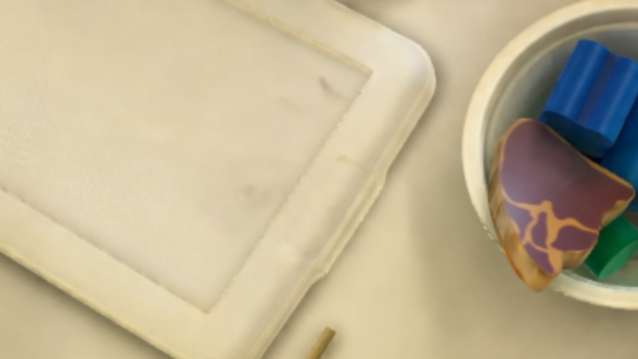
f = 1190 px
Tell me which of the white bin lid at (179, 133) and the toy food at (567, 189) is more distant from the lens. white bin lid
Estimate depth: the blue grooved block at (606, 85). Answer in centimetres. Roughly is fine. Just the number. 54
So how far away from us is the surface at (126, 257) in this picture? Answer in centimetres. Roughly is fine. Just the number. 62
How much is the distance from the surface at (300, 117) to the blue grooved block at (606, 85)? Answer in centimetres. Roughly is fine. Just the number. 17
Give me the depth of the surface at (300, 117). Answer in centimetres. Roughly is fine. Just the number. 63
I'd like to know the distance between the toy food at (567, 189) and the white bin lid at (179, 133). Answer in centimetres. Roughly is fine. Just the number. 22
